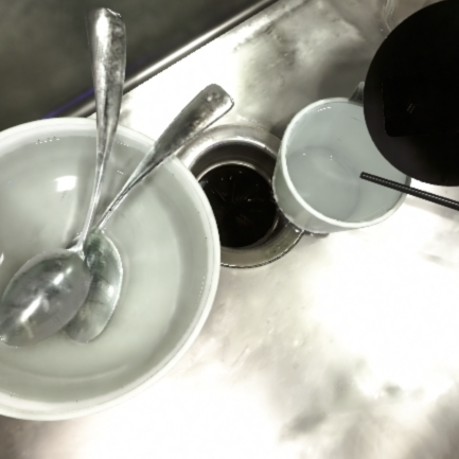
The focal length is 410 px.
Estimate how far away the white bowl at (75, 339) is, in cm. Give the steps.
Physical span ≈ 16.5 cm
Edges: (60, 117), (60, 419)
Span in the image = 419 - 117 = 302 px
Depth = focal length · physical span / span in the image = 410 · 16.5 / 302 = 22.4 cm
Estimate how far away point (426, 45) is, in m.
0.212
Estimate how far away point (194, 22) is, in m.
0.321
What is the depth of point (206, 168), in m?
0.364
